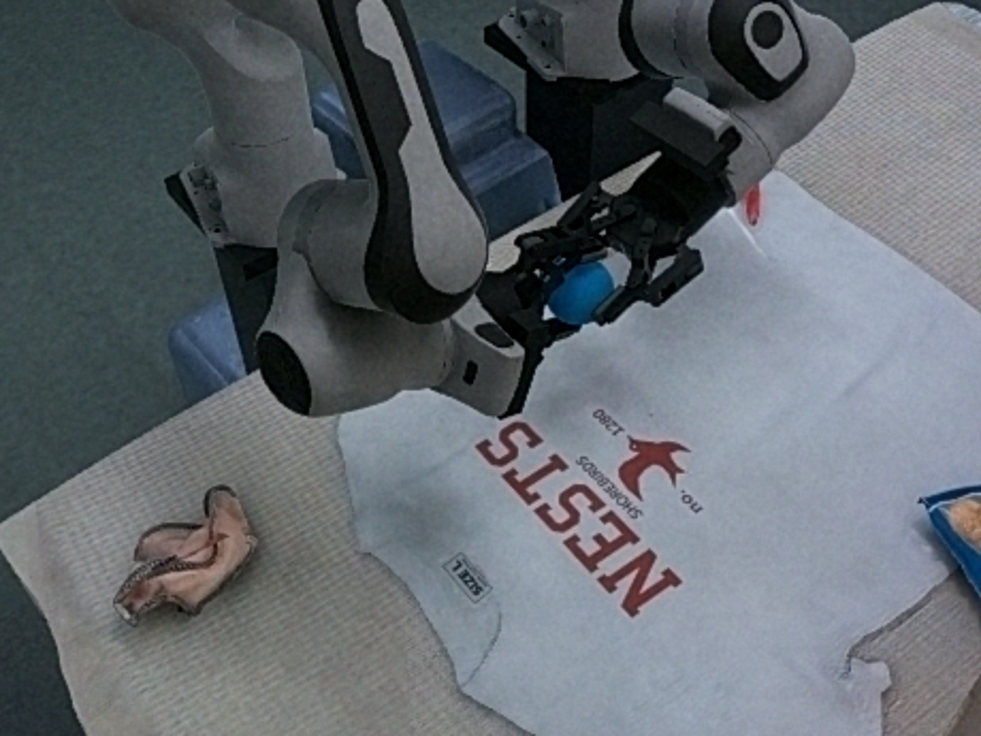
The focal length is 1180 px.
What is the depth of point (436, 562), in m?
1.089
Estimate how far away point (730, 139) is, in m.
1.029
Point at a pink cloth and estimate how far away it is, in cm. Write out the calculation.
Pixel: (205, 557)
Edge pixels: (123, 618), (241, 509)
Span in pixels = √((241 - 123)² + (618 - 509)²) = 161 px
Actual span ≈ 15.2 cm
Depth = focal length × actual span / span in pixels = 1180 × 15.2 / 161 = 111.4 cm
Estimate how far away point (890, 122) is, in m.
1.450
